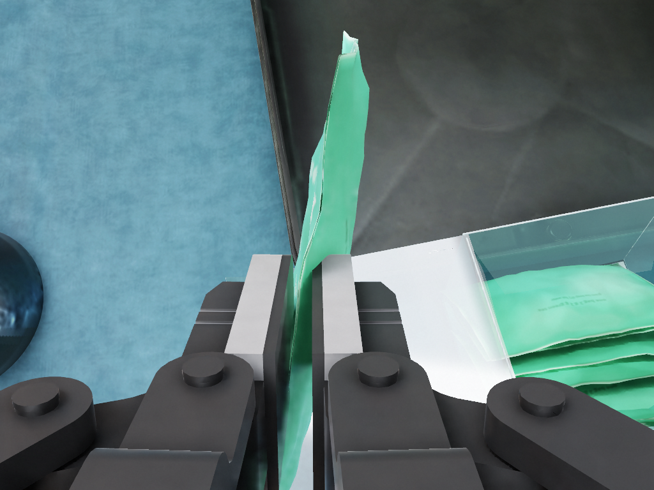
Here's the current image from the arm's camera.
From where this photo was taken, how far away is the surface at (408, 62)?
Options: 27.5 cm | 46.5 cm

46.5 cm

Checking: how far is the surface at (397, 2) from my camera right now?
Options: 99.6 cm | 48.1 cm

48.1 cm

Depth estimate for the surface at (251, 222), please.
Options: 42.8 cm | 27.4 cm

42.8 cm

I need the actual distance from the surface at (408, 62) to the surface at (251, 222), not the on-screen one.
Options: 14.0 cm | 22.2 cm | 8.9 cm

14.0 cm

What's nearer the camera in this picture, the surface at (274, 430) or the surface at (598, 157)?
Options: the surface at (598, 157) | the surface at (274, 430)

the surface at (274, 430)

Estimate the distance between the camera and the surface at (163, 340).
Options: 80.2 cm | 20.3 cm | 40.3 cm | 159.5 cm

40.3 cm

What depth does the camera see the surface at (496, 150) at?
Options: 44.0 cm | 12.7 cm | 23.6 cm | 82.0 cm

44.0 cm

